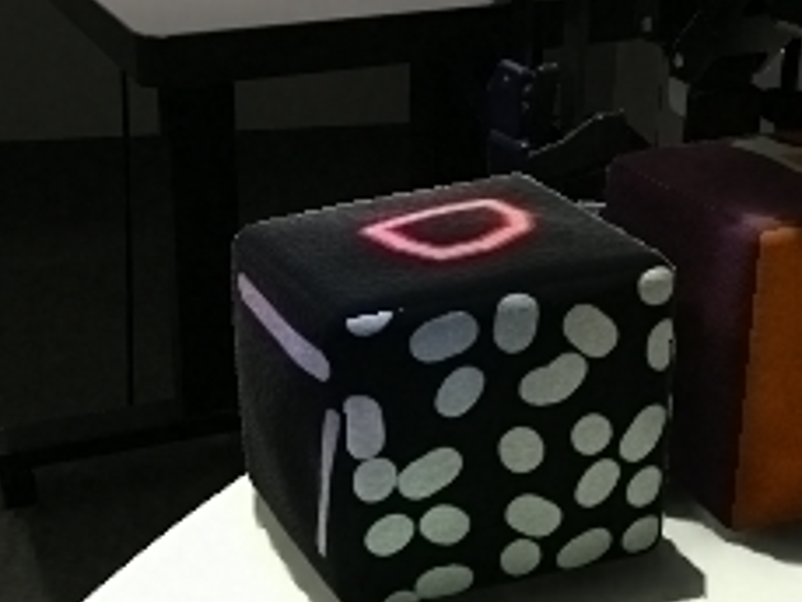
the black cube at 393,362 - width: 10.6 centimeters
